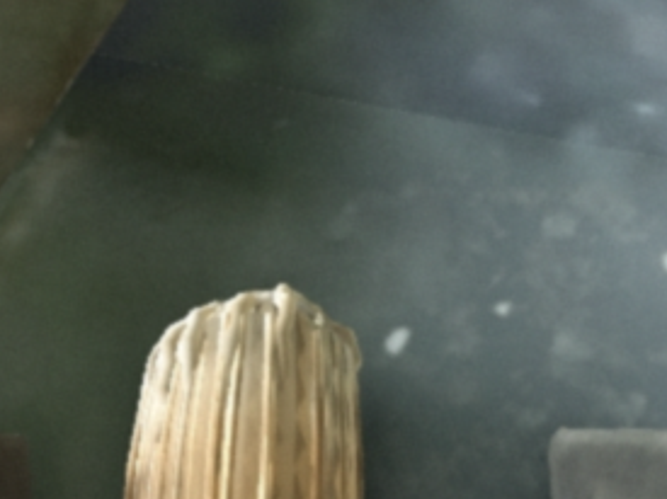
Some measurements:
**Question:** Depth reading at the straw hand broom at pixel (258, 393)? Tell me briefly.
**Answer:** 8.0cm.

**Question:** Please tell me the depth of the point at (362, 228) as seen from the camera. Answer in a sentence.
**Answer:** That's 14.9cm.

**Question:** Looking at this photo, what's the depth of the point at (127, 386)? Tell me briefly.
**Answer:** Looks like 11.5cm.

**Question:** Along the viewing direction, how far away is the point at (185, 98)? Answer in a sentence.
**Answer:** The depth is 16.9cm.

